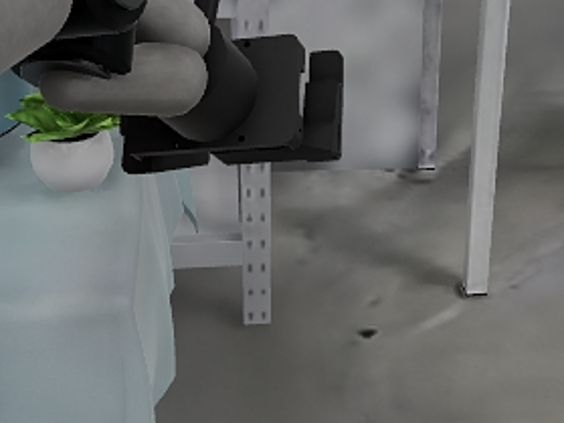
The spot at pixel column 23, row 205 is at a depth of 85.7cm.
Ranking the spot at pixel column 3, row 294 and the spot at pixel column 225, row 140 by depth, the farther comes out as the spot at pixel column 3, row 294.
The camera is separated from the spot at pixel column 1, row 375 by 73.8cm.
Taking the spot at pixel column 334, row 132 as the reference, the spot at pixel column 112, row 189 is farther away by 33.7cm.
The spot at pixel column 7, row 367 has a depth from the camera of 73.6cm.
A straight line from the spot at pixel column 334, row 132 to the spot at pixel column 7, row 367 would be 33.5cm long.
